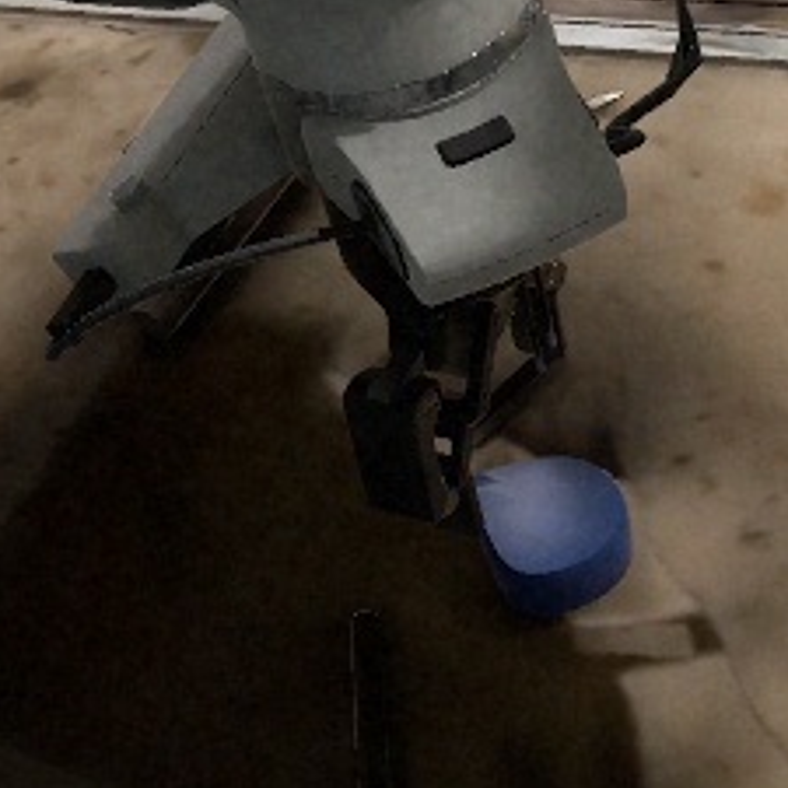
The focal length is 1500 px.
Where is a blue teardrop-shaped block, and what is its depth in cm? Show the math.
Location: (569, 520)
Endpoints: (540, 458), (570, 612)
Apparent size = √((570 − 540)² + (612 − 458)²) = 157 px
True size ≈ 6.5 cm
Distance from the camera = focal length × true size ÷ apparent size = 1500 × 6.5 ÷ 157 = 62.1 cm
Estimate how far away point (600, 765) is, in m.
0.563
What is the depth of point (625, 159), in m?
0.778
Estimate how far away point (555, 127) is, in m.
0.413
